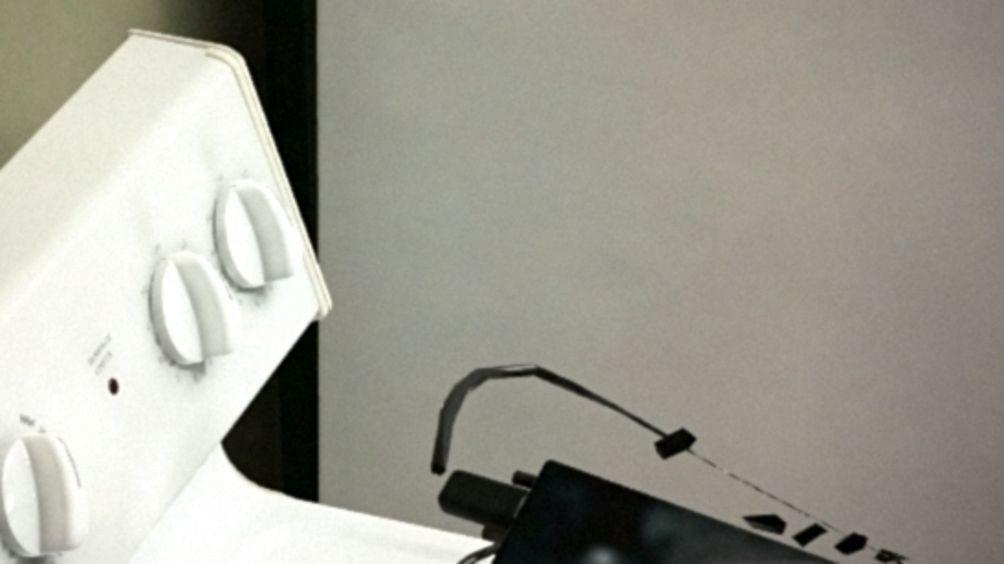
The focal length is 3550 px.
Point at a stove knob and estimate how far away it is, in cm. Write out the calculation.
Pixel: (185, 288)
Edges: (182, 252), (206, 358)
Apparent span = √((206 - 182)² + (358 - 252)²) = 109 px
Physical span ≈ 4.9 cm
Depth = focal length · physical span / apparent span = 3550 · 4.9 / 109 = 159.6 cm
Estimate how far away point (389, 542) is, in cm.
172.4
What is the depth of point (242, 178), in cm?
163.3
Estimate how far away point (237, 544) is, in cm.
171.5
